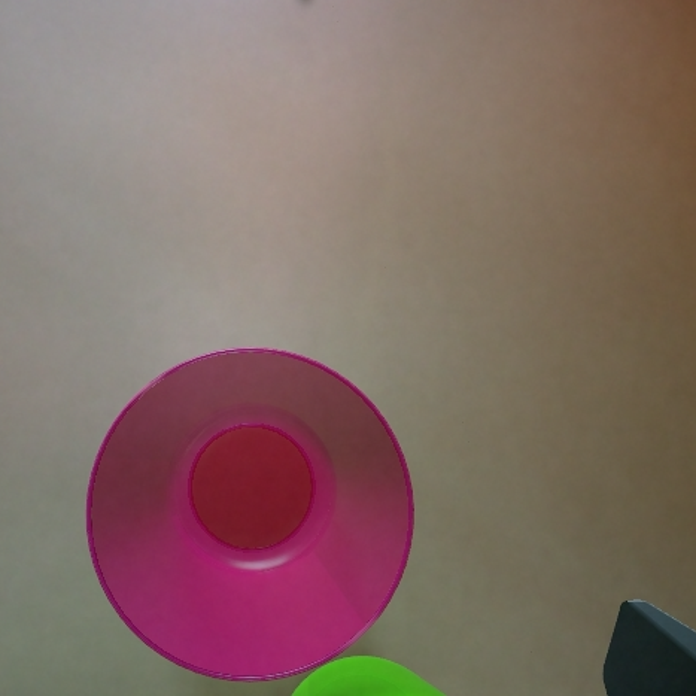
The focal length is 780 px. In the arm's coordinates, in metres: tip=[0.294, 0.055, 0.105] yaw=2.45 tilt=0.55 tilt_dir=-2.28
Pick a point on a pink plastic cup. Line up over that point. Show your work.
Pink plastic cup: pixel (209, 562)
Going straight down, the gripper lands at: (253, 511)
Gap right in the picture ≈ -0.014 m
Gap up in the picture ≈ -0.016 m
Picture right, in the arm's axes = (cos(yaw), sin(yaw)) = (cos(2.45), sin(2.45)) = (-0.770, 0.638)
Picture up, in the arm's axes = (-sin(yaw), cos(yaw)) = (-0.638, -0.770)
Move = gap right · picture right + gap up · picture up = -0.014 · (-0.770, 0.638) + (-0.016) · (-0.638, -0.770) = (0.021, 0.003) m
New position = tip + move = (0.294, 0.055) + (0.021, 0.003) = (0.315, 0.058) m
Length of the move = √(0.021² + 0.003²) = 0.021 m
Lined up before moving (within 0.02 m)? 0.021 ≥ 0.02, so no
